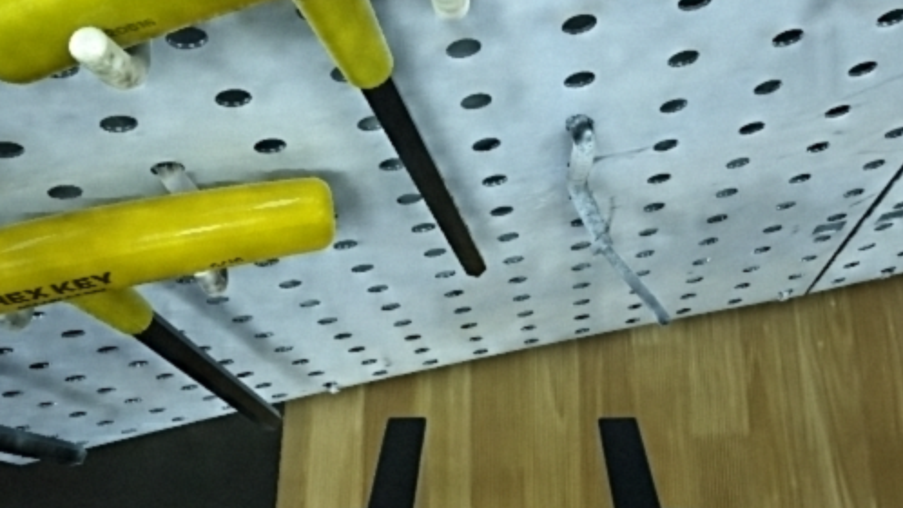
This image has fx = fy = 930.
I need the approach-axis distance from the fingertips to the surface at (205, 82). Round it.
0.04m
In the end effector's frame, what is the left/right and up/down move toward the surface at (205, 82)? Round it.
left: 0.06m; up: 0.07m
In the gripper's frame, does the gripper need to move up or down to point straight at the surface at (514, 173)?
up
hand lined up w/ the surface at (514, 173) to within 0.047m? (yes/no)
yes
